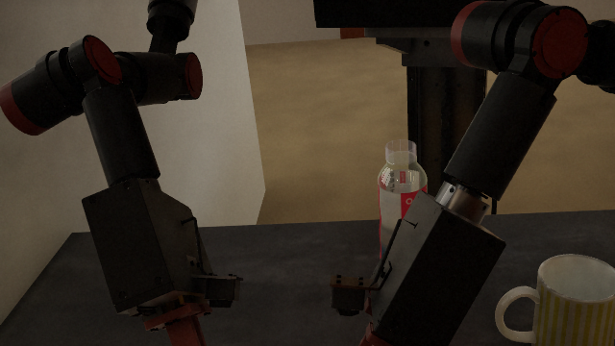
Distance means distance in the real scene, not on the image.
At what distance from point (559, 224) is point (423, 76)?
0.398 m

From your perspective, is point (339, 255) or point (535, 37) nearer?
point (535, 37)

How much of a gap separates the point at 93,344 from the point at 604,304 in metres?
0.560

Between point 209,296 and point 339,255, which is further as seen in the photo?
point 339,255

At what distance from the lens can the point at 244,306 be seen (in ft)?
2.528

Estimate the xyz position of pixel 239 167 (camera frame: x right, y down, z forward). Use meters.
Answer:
(-0.237, -0.018, 2.158)

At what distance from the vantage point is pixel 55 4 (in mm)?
955

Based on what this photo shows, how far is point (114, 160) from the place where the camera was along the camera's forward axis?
501 mm

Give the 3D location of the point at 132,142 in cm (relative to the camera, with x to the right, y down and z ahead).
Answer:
(-14.4, -2.5, 50.7)

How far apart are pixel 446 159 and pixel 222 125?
3.103 ft

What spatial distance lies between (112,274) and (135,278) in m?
0.016

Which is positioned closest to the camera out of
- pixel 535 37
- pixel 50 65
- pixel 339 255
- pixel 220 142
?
pixel 535 37

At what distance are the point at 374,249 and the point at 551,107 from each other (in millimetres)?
465

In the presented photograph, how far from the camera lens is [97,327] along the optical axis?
760 millimetres

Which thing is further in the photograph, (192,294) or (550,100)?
(192,294)

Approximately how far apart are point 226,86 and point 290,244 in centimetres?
122.6

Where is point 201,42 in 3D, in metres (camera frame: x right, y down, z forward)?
(-0.301, -0.369, 1.753)

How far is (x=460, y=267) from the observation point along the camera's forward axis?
0.374 metres

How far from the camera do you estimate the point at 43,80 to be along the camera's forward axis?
52.6 centimetres

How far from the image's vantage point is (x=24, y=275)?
83.8cm

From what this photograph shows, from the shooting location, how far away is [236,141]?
2.134m

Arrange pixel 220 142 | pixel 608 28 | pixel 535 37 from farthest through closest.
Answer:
pixel 220 142 > pixel 608 28 > pixel 535 37

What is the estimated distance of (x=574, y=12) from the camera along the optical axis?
41.8cm
